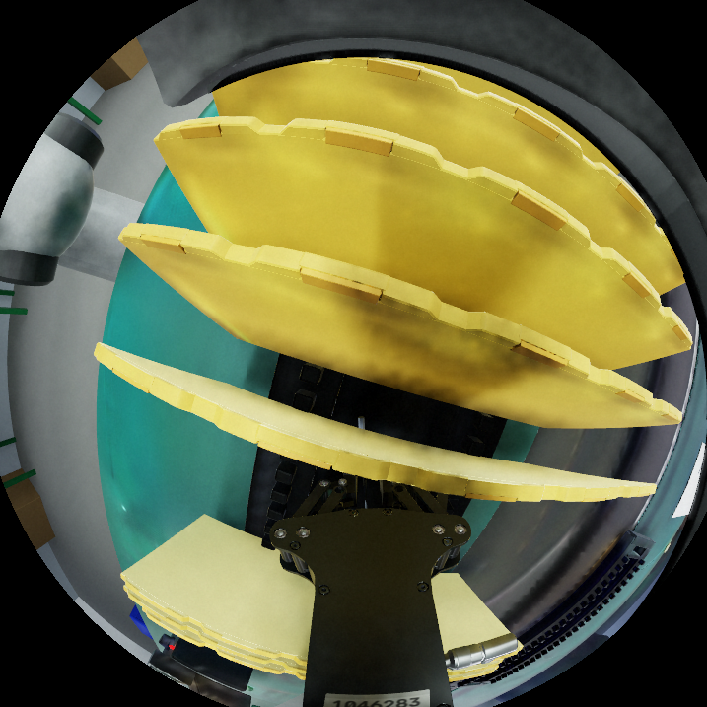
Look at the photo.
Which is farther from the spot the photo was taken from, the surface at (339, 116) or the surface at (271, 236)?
The surface at (271, 236) is the more distant one.
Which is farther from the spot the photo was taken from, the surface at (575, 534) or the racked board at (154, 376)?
The surface at (575, 534) is the more distant one.
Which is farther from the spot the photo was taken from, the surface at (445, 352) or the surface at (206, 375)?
The surface at (206, 375) is the more distant one.
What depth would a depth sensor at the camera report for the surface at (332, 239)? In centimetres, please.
Approximately 8.3 cm.
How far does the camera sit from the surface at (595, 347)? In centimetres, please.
I'd estimate 8.5 cm.
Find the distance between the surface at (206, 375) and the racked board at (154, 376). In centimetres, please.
~14.6 cm
